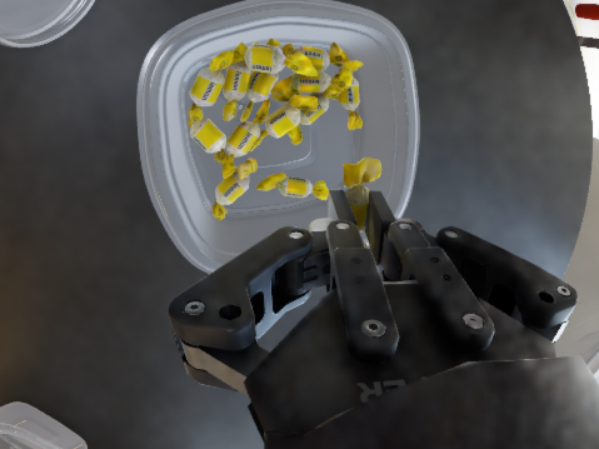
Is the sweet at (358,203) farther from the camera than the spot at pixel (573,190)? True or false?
False.
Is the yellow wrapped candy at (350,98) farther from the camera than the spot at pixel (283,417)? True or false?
True.
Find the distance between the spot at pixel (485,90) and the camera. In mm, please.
Around 282 millimetres.
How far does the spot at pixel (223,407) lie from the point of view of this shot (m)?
Around 0.372 metres.
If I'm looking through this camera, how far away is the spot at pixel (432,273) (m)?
Around 0.093 metres.
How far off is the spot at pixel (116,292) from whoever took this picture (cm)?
Around 26.6 centimetres.
